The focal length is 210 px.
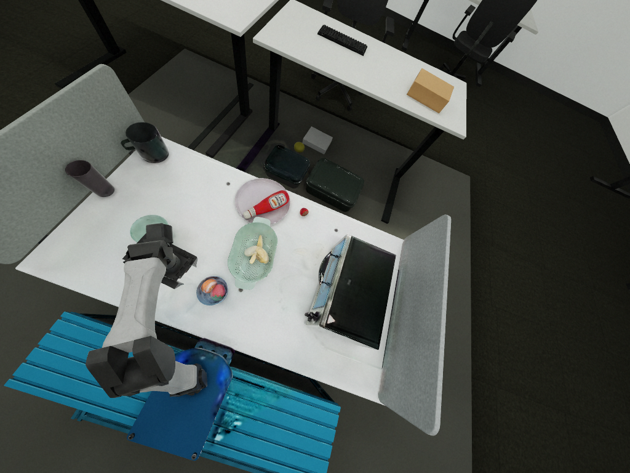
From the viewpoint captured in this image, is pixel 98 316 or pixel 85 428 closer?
pixel 98 316

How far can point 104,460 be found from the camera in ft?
3.31

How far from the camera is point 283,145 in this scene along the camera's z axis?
1.99 metres

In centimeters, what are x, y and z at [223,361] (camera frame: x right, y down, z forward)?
(-31.0, 42.0, 70.5)

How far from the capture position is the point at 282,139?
200.7 centimetres

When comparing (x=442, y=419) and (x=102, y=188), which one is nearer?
(x=102, y=188)

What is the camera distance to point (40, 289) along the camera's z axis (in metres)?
1.20

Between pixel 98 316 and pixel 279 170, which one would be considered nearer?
pixel 98 316

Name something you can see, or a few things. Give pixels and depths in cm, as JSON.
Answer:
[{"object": "computer keyboard", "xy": [334, 35], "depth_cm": 149.1}, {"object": "tall dark cup", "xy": [77, 172], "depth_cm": 81.6}, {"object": "toaster oven", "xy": [343, 276], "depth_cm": 79.0}, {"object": "green strainer", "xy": [261, 223], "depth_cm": 91.4}, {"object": "cardboard box", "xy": [433, 87], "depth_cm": 138.5}, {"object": "big black cup", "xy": [145, 145], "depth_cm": 91.9}]

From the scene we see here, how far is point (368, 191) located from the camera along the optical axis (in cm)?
199.6

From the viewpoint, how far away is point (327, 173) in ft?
5.81

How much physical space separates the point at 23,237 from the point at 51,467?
1101 mm

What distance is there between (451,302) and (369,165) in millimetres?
1444

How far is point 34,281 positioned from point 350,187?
211.1 centimetres

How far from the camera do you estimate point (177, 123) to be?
5.958 ft

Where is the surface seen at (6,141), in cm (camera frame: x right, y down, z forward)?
(-91.4, -28.0, 62.0)

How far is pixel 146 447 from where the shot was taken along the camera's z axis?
105.5 centimetres

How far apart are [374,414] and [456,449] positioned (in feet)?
1.94
